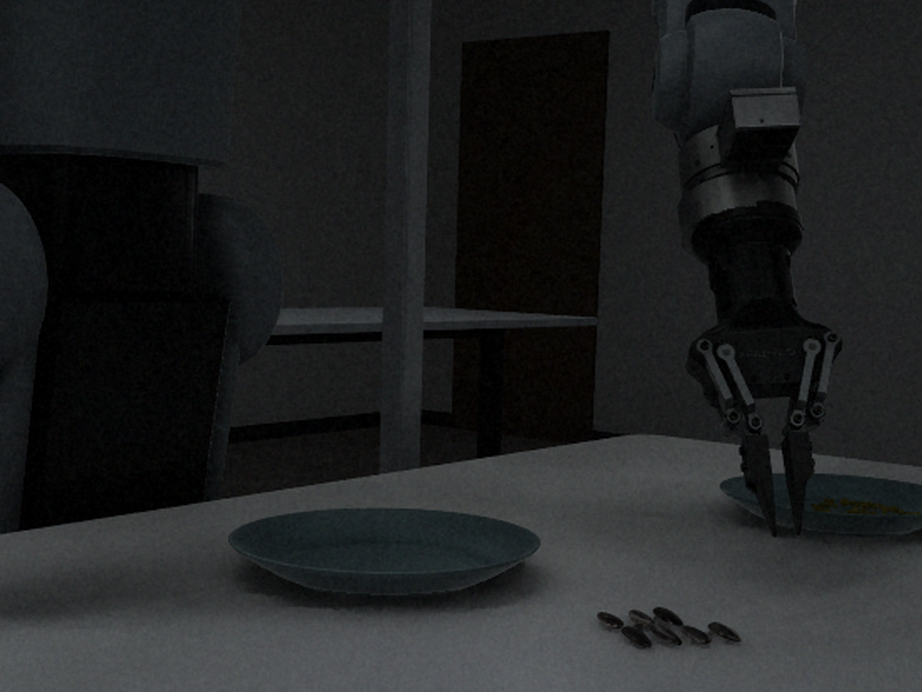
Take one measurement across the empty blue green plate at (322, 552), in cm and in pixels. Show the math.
Real size ≈ 17.0 cm
Edge pixels: (238, 552), (535, 552)
Size in pixels = 535 - 238 = 297 px
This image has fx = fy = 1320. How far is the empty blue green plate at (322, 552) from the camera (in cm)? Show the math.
Depth = focal length * real size / size in pixels = 1320 * 17.0 / 297 = 75.6 cm
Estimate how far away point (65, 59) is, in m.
0.879
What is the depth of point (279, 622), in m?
0.679
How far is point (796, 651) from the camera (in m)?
0.662
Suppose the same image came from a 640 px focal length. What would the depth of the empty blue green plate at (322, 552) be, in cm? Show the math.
Depth = focal length * real size / size in pixels = 640 * 17.0 / 297 = 36.6 cm
